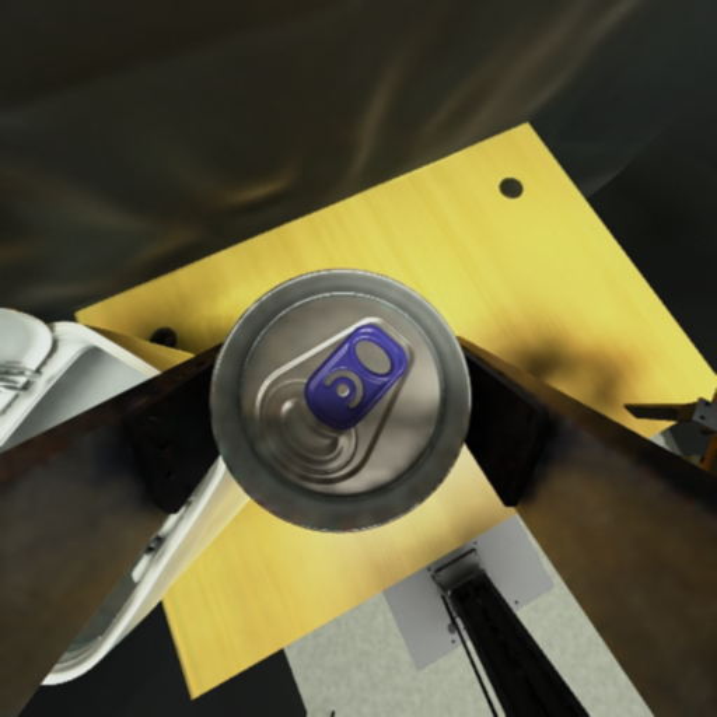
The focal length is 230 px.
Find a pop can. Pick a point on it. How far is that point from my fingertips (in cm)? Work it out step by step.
Where the fingertips would meet: pixel (346, 371), depth ≈ 8.3 cm
Pop can: pixel (384, 385), depth ≈ 5.1 cm
Forward = object depth - fingertip depth = 5.1 - 8.3 = -3.2 cm
Right of the fingertips ≈ 1.0 cm
Down from the fingertips ≈ 0.1 cm
Distance = sqrt(forward^2 + right^2 + down^2) = sqrt((-3.2)^2 + 1.0^2 + 0.1^2) = 3.4 cm
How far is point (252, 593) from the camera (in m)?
0.422
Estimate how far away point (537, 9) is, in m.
0.323
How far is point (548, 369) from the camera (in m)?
0.496
